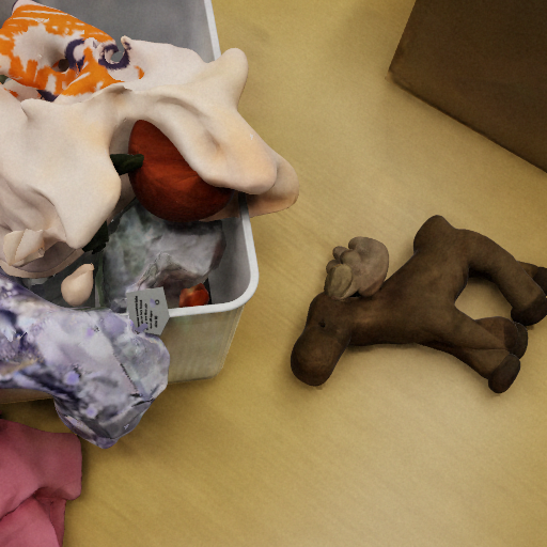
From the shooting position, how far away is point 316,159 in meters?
0.80

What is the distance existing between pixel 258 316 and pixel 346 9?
340 millimetres

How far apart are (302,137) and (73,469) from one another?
35.3cm

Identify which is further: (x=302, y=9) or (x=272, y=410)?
(x=302, y=9)

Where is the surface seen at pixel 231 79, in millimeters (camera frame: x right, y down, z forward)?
(-26, -121, 566)

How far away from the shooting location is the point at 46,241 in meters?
0.53

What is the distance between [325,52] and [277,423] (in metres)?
0.36

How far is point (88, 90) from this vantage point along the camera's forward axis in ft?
1.90

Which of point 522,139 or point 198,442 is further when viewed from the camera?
point 522,139

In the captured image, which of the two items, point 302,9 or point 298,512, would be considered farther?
point 302,9

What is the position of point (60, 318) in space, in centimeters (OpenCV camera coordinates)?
(-12.2, 2.6, 52.1)

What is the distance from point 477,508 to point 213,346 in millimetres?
240

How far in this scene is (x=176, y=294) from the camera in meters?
0.64

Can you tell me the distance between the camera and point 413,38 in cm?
78.8

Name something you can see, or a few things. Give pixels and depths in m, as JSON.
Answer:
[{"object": "brown moose", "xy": [366, 300], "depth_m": 0.700}, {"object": "purple patterned cloth", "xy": [95, 361], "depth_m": 0.531}]

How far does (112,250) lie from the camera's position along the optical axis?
0.59 meters

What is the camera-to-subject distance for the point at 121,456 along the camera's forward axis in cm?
67.0

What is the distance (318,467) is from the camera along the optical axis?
68.4 cm
